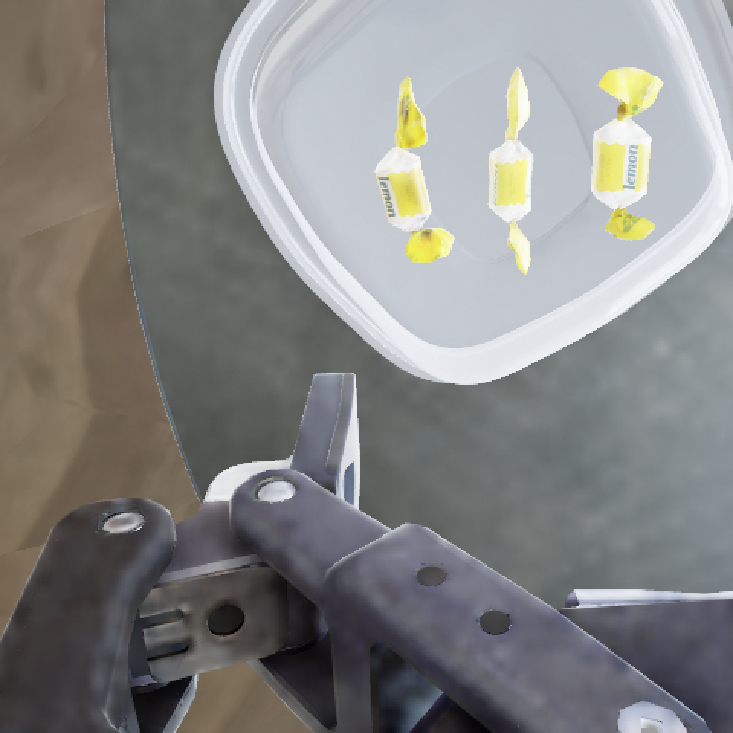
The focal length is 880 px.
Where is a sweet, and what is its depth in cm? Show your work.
Pixel: (513, 199)
Edge pixels: (507, 243), (515, 70)
Apparent size = sqrt((515 - 507)^2 + (243 - 70)^2) = 173 px
Physical size: about 5.1 cm
Distance from the camera = focal length * physical size / apparent size = 880 * 5.1 / 173 = 25.9 cm
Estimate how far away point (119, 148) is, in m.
0.330
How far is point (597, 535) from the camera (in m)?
0.402
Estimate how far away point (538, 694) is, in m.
0.073
